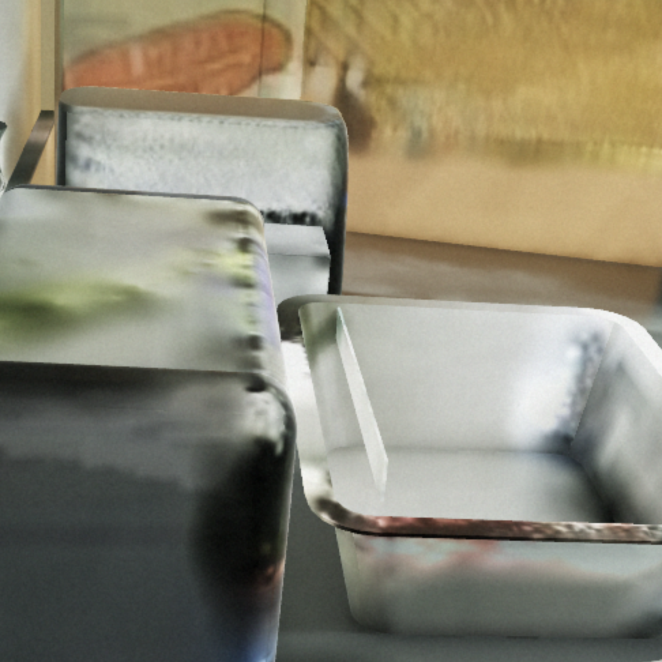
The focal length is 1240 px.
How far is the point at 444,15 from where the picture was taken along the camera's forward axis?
130.2cm

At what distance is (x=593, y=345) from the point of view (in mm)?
950

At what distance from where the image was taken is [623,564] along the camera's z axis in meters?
0.695

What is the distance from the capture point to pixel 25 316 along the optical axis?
2.112 ft

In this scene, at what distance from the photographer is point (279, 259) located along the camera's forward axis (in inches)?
37.20

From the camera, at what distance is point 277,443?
1.910 feet

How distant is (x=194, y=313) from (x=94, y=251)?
0.349ft

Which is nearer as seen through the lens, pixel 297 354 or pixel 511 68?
pixel 297 354

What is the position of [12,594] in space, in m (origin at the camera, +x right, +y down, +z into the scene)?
(-0.154, 0.128, 0.603)

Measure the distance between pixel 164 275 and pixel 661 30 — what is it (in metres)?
0.768

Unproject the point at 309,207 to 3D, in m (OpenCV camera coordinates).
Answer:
(-0.018, -0.107, 1.084)

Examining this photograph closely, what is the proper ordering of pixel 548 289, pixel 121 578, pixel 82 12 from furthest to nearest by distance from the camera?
1. pixel 548 289
2. pixel 82 12
3. pixel 121 578

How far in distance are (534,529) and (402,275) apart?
64.1 cm

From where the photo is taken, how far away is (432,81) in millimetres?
1328

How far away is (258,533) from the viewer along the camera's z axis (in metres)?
0.598

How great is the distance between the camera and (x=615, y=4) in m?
1.278

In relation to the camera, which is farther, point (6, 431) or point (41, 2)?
point (41, 2)

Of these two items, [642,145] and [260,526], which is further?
[642,145]

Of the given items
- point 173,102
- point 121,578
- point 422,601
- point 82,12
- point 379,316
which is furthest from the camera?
point 82,12

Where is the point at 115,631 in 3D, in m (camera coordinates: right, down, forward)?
(-0.107, 0.149, 0.617)

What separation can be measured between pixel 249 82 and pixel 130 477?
800 millimetres

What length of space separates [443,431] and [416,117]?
0.506 metres

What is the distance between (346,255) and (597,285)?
265 mm
